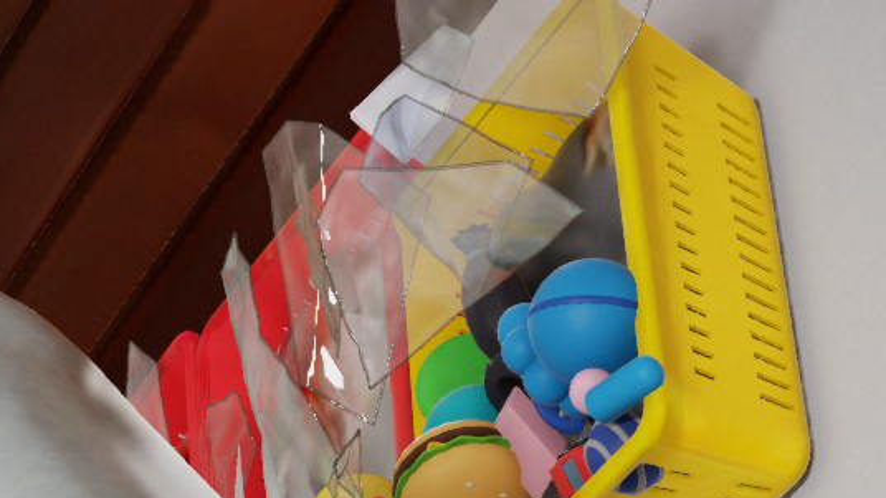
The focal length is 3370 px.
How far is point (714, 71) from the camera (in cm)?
87.8
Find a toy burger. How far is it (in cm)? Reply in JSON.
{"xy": [455, 474], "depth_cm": 83.9}
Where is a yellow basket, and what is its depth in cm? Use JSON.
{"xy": [776, 442], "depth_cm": 80.8}
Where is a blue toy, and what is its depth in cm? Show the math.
Location: (577, 341)
Opposite edges: (537, 358), (634, 328)
Apparent size = sqrt((634 - 537)^2 + (358 - 328)^2) = 102 px
Real size: about 2.5 cm
Distance = focal length * real size / apparent size = 3370 * 2.5 / 102 = 82.6 cm
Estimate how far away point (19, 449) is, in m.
0.56
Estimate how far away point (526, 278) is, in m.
0.89
